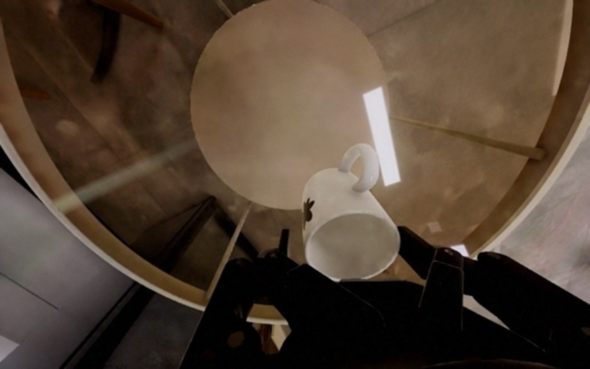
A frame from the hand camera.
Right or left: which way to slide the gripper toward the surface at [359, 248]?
right

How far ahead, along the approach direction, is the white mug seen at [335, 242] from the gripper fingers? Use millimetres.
around 21 mm

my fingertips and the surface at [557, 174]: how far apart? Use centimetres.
around 25.7 cm

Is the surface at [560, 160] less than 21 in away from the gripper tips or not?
yes

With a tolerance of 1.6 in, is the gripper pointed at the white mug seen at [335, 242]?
yes

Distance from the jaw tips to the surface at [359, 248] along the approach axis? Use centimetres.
around 0.6 cm

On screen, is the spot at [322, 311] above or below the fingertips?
below

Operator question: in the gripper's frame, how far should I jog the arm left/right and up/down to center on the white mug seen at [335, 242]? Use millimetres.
right: 1 mm / down: 22 mm

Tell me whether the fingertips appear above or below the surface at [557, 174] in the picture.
below

